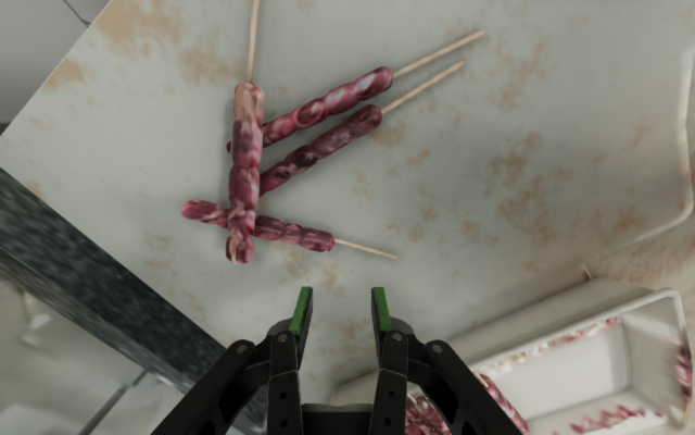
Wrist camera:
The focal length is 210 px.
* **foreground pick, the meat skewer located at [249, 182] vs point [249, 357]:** point [249, 357]
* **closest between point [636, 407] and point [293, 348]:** point [293, 348]
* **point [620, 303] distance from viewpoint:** 20.8 cm
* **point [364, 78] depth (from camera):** 15.7 cm
